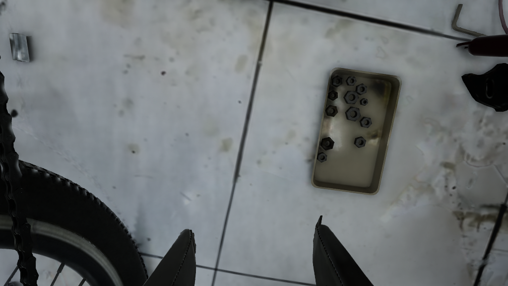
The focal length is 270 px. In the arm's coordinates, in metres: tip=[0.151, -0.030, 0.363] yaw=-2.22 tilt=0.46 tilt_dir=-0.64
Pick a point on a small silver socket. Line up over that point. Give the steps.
Small silver socket: at (17, 44)
Spot straight below the gripper: (255, 137)
Error right in the image ≈ -0.318 m
Error up in the image ≈ 0.130 m
Image right, in the arm's axes = (cos(yaw), sin(yaw)) = (cos(-2.22), sin(-2.22)) = (-0.605, -0.797)
Image up, in the arm's axes = (-sin(yaw), cos(yaw)) = (0.797, -0.605)
Move = error right × image right + error up × image up = -0.318 × (-0.605, -0.797) + 0.130 × (0.797, -0.605) = (0.296, 0.175) m
Goal = tip + move = (0.151, -0.030) + (0.296, 0.175) = (0.447, 0.145) m
Length of the move = √(0.296² + 0.175²) = 0.344 m
Lined up before moving (within 0.02 m)? 0.344 ≥ 0.02, so no
